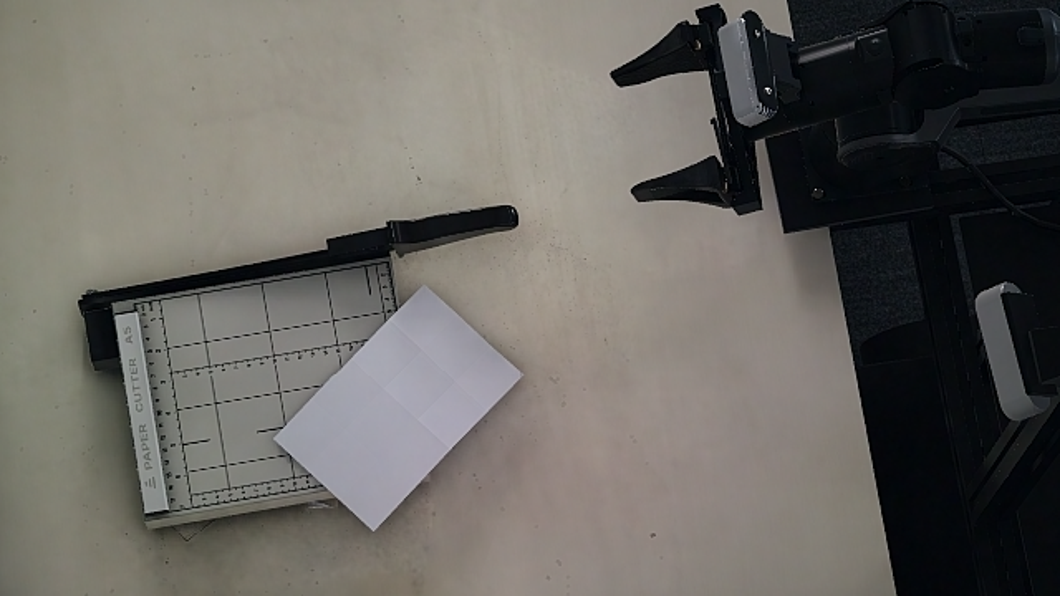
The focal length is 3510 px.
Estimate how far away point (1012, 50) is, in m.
2.560
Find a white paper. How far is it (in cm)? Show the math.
Pixel: (433, 389)
Edge pixels: (323, 484), (471, 328)
Size in pixels = √((471 - 323)² + (484 - 328)²) = 215 px
Actual size ≈ 17.0 cm
Distance from the camera = focal length × actual size / size in pixels = 3510 × 17.0 / 215 = 277.5 cm
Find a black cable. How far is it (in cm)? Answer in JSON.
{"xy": [1011, 207], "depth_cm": 279.1}
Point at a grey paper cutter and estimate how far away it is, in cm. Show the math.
Pixel: (219, 376)
Edge pixels: (233, 274), (273, 508)
Size in pixels = √((273 - 233)² + (508 - 274)²) = 237 px
Actual size ≈ 18.8 cm
Distance from the camera = focal length × actual size / size in pixels = 3510 × 18.8 / 237 = 278.4 cm
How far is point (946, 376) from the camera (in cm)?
278.2
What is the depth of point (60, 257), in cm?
277.2
